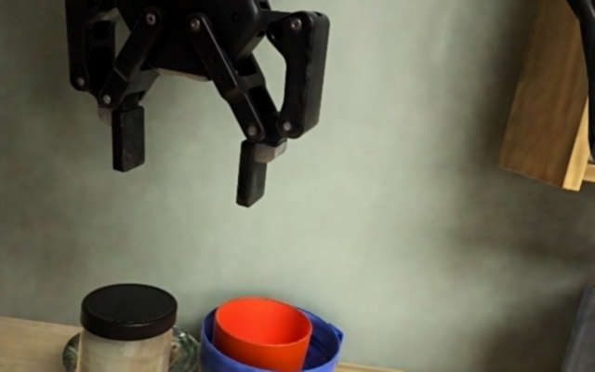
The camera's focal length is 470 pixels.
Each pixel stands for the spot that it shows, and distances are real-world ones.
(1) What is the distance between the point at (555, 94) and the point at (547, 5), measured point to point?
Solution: 3.2 inches
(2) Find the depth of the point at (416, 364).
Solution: 17.2 inches
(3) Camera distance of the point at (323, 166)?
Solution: 15.6 inches
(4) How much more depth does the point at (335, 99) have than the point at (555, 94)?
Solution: 2.2 inches
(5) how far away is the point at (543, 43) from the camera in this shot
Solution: 14.0 inches
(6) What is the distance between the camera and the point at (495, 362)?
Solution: 17.4 inches
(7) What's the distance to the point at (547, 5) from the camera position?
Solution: 14.2 inches
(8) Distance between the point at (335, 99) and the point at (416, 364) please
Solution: 10.0 inches
